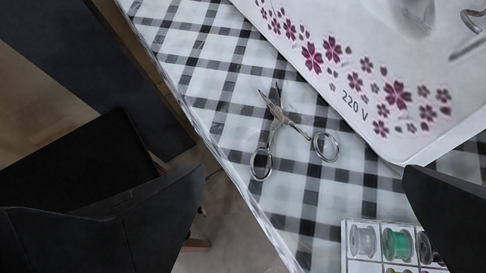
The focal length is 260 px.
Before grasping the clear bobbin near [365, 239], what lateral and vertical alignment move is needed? right: 4.3 centimeters and down: 5.6 centimeters
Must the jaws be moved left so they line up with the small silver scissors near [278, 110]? yes
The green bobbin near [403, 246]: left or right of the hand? right
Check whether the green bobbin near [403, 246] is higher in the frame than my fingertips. no
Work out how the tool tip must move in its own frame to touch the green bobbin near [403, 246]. right: 6.5 centimeters, down: 5.9 centimeters and forward: 2.3 centimeters
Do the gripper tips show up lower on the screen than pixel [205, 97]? yes
